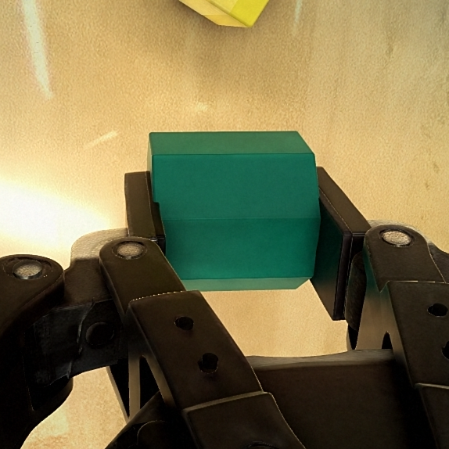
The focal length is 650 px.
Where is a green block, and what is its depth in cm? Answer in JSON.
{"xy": [239, 195], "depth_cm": 14.4}
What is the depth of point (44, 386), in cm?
11.5
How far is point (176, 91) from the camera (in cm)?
21.3
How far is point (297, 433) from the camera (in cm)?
8.3
